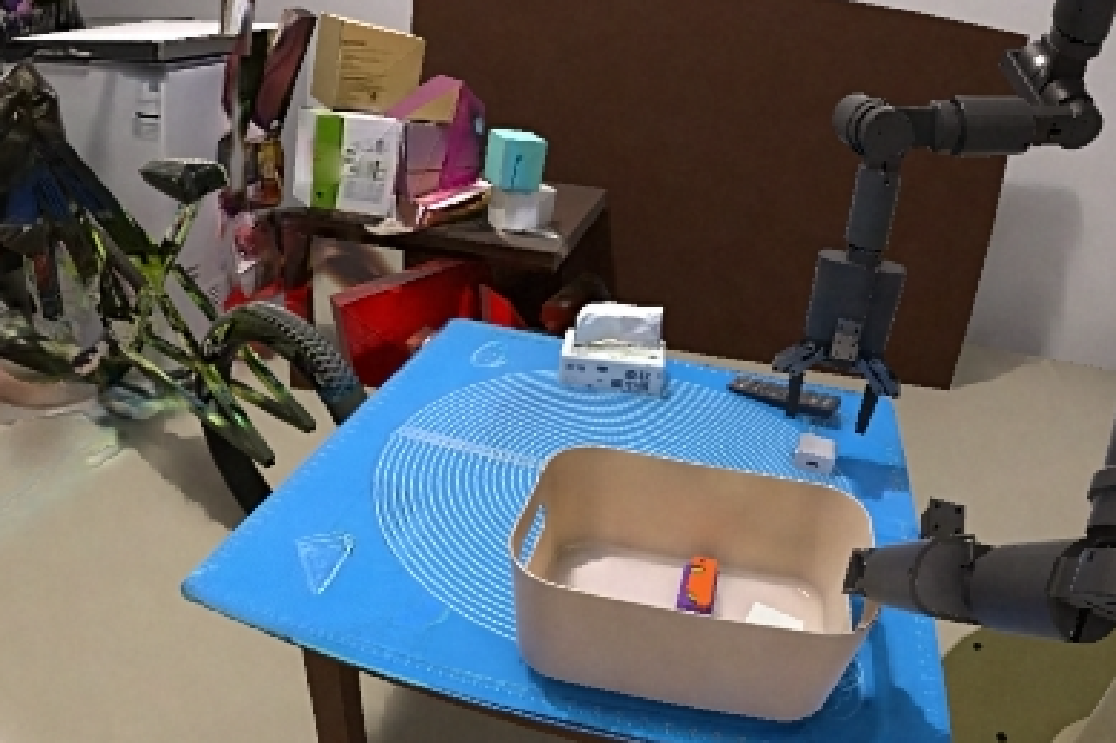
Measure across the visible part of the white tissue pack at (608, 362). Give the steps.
Real size ~ 13.5 cm
Opposite edges: (559, 356), (662, 370)
Size in the image = sqrt((662 - 559)**2 + (370 - 356)**2) = 104 px
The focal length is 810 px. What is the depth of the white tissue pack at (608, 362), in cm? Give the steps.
Depth = focal length * real size / size in the image = 810 * 13.5 / 104 = 105.1 cm
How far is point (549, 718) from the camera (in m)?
0.55
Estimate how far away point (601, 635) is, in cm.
54.5
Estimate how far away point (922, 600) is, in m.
0.37
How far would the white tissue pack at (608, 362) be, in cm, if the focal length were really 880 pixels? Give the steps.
Depth = focal length * real size / size in the image = 880 * 13.5 / 104 = 114.2 cm
